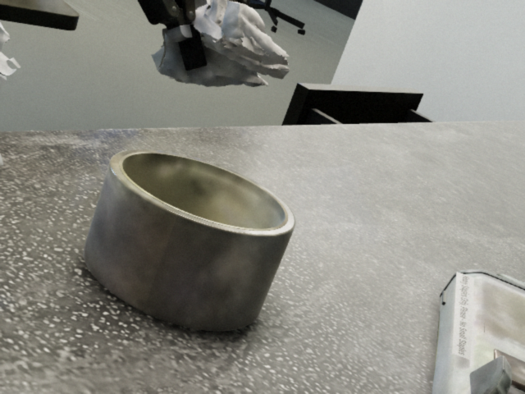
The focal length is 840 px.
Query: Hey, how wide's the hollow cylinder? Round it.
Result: 8 cm
